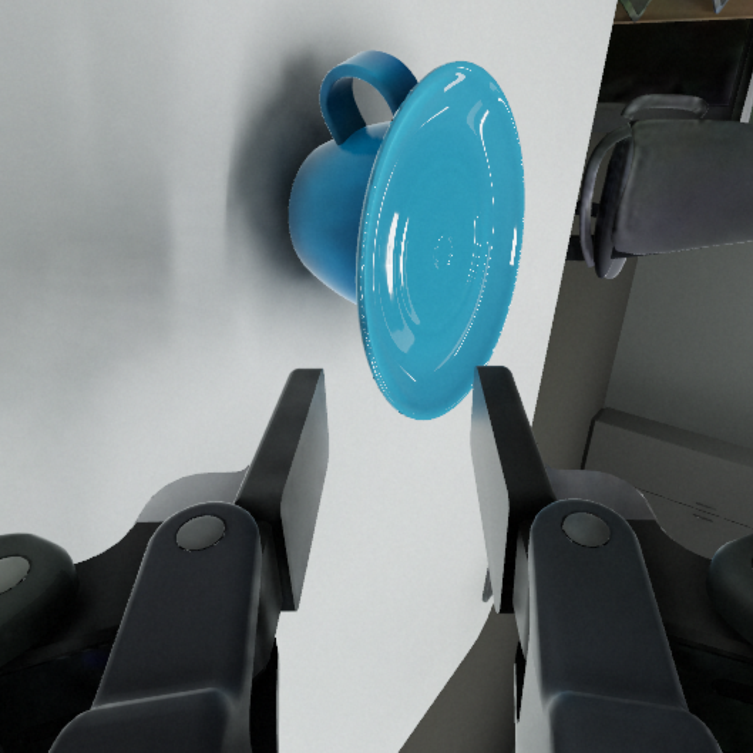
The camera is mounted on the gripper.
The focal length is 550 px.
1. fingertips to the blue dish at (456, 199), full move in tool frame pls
15 millimeters to the right, 26 millimeters up and 74 millimeters forward in the hand's frame.
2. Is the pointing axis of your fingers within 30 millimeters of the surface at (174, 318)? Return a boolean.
False
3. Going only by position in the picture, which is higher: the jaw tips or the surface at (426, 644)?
In the picture, the jaw tips appear higher than the surface at (426, 644).
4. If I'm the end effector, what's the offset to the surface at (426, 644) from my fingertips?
12 millimeters to the right, 282 millimeters down and 152 millimeters forward in the hand's frame.
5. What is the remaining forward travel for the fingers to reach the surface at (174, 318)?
Estimated 38 millimeters.
